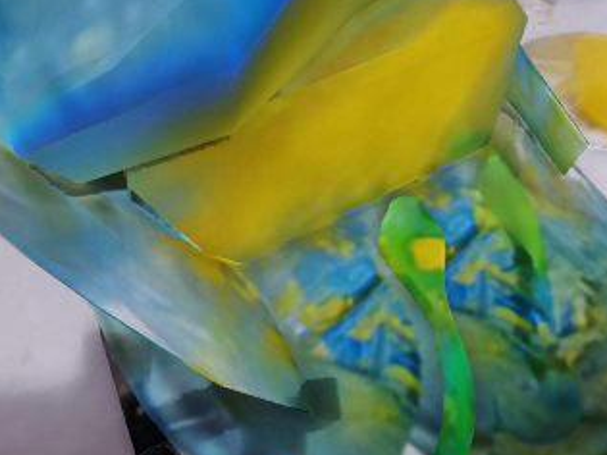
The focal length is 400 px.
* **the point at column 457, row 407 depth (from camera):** 0.191 m
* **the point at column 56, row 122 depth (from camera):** 0.108 m
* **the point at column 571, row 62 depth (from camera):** 0.283 m
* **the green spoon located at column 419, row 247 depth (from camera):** 0.254 m
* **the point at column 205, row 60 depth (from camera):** 0.096 m
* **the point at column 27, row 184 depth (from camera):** 0.195 m
